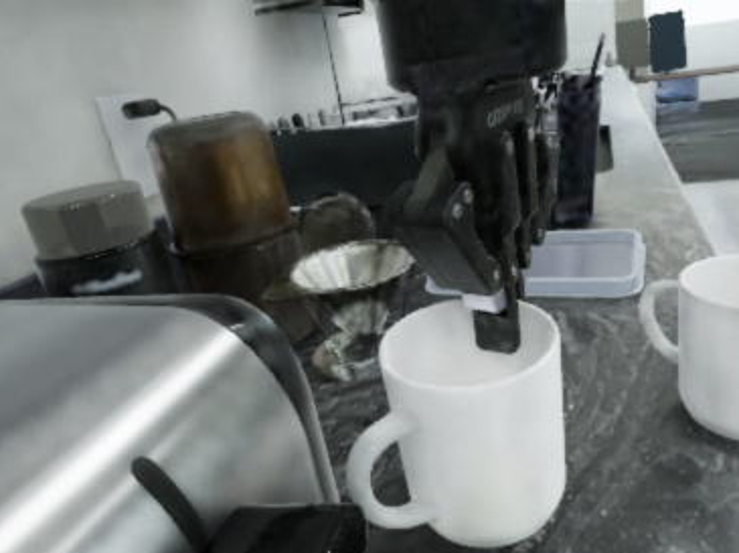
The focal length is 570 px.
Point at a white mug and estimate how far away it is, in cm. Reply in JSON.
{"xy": [432, 361], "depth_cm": 28.9}
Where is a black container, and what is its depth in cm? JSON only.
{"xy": [580, 159], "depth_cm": 67.1}
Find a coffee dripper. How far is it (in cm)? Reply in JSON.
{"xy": [355, 310], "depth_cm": 44.7}
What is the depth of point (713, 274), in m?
0.364
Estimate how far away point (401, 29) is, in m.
0.209
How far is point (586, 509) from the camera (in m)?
0.303
